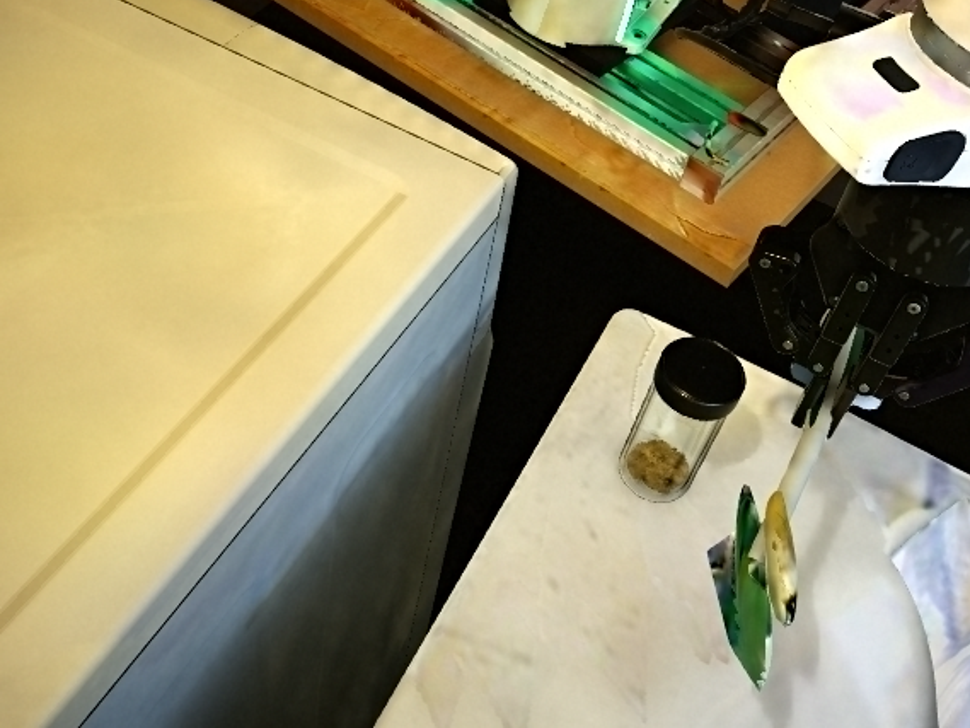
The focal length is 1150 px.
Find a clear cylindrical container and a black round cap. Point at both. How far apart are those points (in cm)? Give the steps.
Clear cylindrical container: at (663, 452), depth ≈ 66.6 cm
Black round cap: at (699, 386), depth ≈ 63.4 cm
Gap in the image plane ≈ 4.3 cm
Depth gap = 66.6 − 63.4 = 3.2 cm
Total distance = √(gap in the image plane² + depth gap²) = √(4.3² + 3.2²) = 5.4 cm
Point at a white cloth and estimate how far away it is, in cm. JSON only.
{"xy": [946, 582], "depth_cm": 70.5}
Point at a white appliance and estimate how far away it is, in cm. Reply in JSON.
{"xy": [268, 48], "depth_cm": 80.3}
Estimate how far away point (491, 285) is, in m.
0.854
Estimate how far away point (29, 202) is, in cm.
66.8
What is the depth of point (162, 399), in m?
0.593
